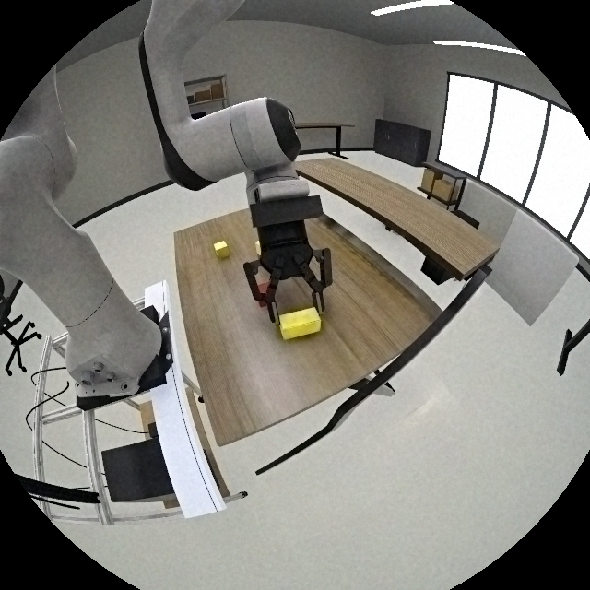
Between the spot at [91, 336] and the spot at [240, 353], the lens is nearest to the spot at [91, 336].
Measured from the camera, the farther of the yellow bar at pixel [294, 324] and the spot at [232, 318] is the spot at [232, 318].
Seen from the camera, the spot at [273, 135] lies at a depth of twenty-one centimetres.
